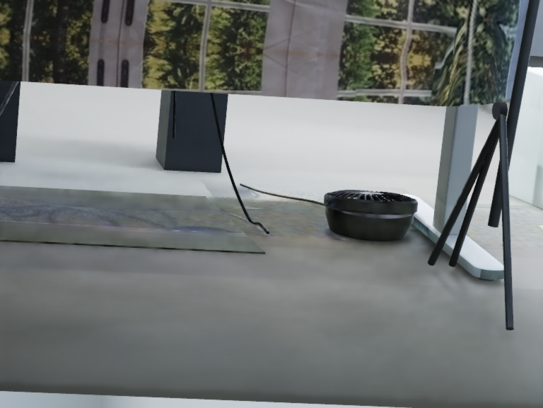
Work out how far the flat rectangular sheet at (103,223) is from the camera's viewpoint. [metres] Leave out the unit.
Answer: 4.49
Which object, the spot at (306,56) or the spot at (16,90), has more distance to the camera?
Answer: spot at (16,90)
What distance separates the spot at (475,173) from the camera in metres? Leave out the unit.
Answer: 4.23
